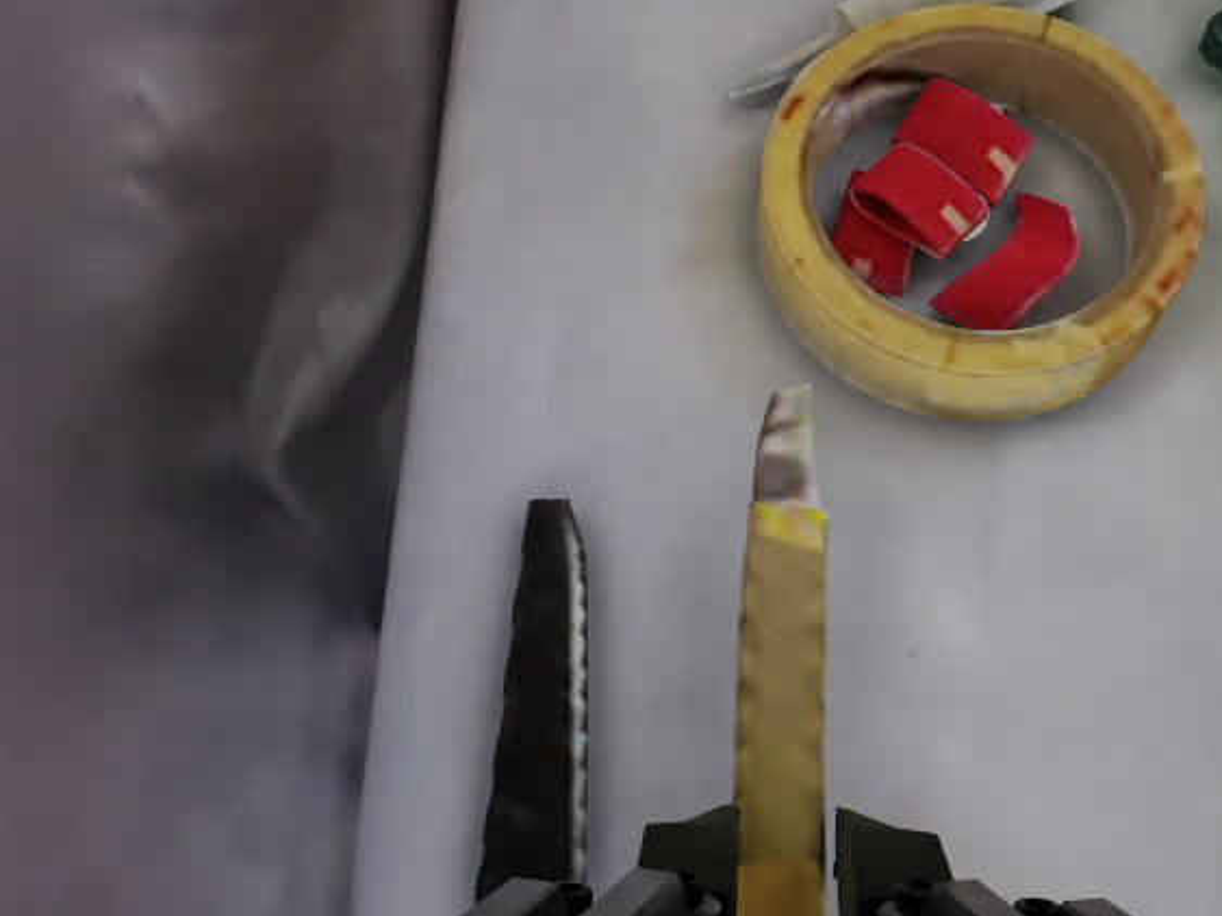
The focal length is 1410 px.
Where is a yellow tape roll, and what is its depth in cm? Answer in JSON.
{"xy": [1014, 42], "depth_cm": 30.8}
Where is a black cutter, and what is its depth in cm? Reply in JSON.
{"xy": [552, 715], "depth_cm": 26.5}
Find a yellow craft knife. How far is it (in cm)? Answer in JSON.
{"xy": [797, 621], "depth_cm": 23.4}
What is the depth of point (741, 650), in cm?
23.4
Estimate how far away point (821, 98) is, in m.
0.30
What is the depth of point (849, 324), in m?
0.28
